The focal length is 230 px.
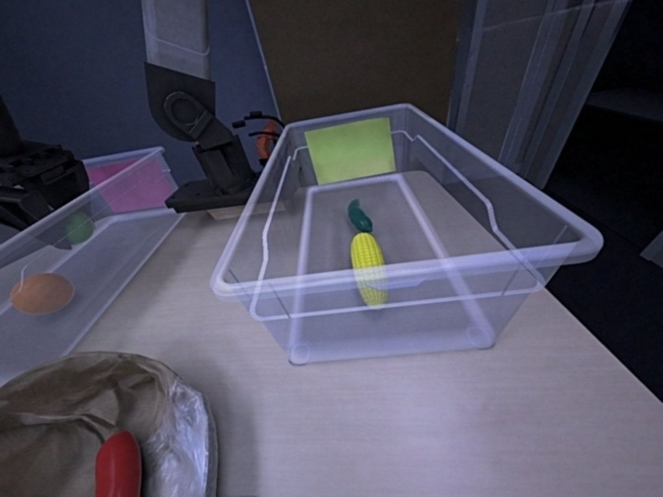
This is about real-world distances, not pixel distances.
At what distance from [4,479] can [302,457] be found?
6.76 inches

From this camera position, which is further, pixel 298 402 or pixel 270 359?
pixel 270 359

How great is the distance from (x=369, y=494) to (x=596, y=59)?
1900mm

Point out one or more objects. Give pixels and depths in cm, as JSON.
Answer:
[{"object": "dark green toy vegetable", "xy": [360, 224], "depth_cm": 27.9}, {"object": "clear box", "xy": [300, 238], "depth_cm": 29.9}, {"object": "red toy chili pepper", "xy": [118, 448], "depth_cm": 14.0}]

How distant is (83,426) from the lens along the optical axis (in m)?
0.160

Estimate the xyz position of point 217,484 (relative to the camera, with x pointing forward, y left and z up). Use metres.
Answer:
(0.139, 0.067, -0.140)

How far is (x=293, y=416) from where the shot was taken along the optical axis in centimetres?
15.9

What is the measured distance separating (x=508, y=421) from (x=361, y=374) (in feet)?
0.296

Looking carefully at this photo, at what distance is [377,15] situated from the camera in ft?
3.413

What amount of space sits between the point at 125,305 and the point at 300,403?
0.777 ft

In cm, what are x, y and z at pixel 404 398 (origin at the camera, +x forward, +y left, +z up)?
(15.7, -4.9, -10.0)

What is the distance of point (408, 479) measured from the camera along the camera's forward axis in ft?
0.422

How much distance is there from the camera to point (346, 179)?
0.392 meters

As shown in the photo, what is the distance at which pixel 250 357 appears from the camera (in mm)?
195

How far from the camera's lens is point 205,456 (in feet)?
0.406

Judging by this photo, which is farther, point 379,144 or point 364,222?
point 379,144

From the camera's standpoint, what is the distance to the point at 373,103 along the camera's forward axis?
49.50 inches

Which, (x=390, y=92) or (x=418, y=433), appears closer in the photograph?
(x=418, y=433)
